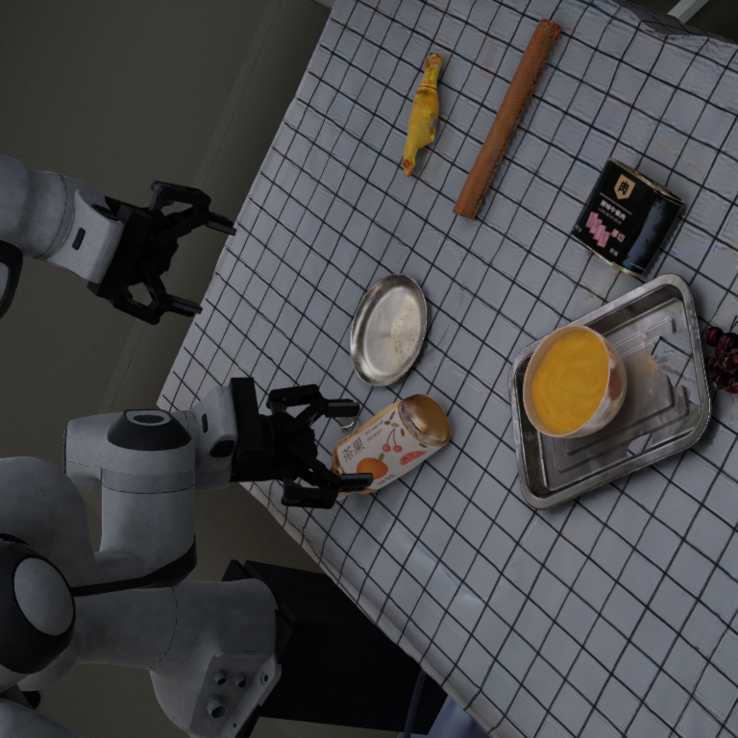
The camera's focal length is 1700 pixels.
Need depth of the brown wooden rolling pin at x=522, y=86 from the camera.
[A] 1.9 meters [B] 0.4 meters [C] 0.9 meters [D] 4.2 meters
[A]
From this vantage point, how far off is the fruit drink bottle at x=404, y=430?
[A] 4.0 meters [B] 1.3 meters [C] 1.9 meters [D] 2.7 meters
[C]
How far from the camera would you say the surface at x=246, y=459 is?
[A] 3.2 meters [B] 1.8 meters
[B]
How far is the surface at x=348, y=113 away from the brown wooden rolling pin at x=522, y=86?
[A] 0.2 meters [B] 0.3 meters [C] 0.7 meters
[B]
Depth estimate for the surface at x=406, y=102, please.
[A] 2.1 meters [B] 1.2 meters
[A]
Could you figure out which of the surface at x=729, y=202 and the yellow rubber chicken at x=425, y=122 is farther away?
[A] the surface at x=729, y=202 [B] the yellow rubber chicken at x=425, y=122
[B]
